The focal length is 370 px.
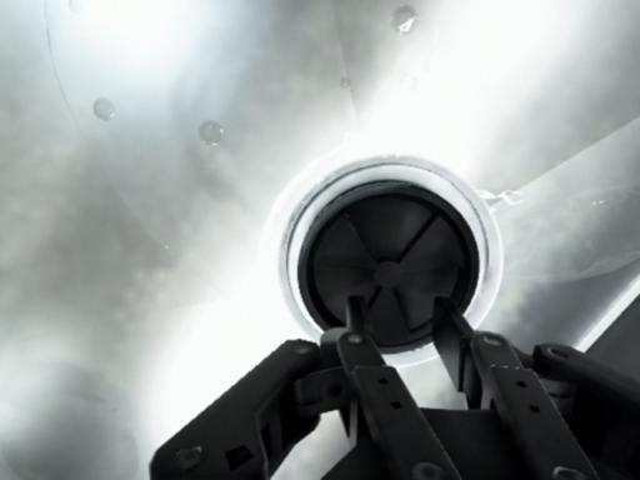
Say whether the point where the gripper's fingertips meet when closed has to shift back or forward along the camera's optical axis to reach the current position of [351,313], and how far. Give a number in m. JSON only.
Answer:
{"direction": "back", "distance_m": 0.020}

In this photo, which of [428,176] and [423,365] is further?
[423,365]

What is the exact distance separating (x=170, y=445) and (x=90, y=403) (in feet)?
0.602

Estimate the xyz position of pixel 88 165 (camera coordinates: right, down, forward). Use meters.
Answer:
(-0.116, -0.037, 0.184)

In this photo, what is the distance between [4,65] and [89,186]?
64mm

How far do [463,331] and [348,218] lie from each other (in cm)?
7.3

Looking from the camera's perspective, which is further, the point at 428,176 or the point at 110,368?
the point at 110,368

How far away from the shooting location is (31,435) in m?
0.226

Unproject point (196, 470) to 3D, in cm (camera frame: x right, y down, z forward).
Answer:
(-2.5, 4.6, 7.4)

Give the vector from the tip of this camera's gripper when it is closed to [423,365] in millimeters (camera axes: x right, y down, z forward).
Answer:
(23, 37, 41)

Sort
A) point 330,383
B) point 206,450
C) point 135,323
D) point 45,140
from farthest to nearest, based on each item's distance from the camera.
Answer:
1. point 135,323
2. point 45,140
3. point 330,383
4. point 206,450

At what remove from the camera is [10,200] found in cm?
18.9

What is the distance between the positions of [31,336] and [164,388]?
80mm

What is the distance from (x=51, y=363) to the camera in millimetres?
214

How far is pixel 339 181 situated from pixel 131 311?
0.446 ft

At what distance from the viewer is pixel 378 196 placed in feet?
0.577

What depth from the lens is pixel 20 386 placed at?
0.715 feet

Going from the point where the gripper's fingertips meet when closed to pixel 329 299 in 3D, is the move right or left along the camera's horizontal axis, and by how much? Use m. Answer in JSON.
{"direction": "left", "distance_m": 0.031}

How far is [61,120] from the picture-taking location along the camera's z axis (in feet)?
0.586

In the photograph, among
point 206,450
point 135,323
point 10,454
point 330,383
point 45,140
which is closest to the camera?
point 206,450

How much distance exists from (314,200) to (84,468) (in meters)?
0.223

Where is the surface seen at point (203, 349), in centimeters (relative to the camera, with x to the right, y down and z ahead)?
(-6.7, 6.3, 21.1)

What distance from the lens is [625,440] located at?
96mm

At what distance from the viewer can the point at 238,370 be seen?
8.42 inches

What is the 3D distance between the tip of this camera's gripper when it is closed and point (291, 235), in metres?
0.069

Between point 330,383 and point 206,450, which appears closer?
point 206,450

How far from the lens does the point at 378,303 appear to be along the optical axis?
18.7 cm
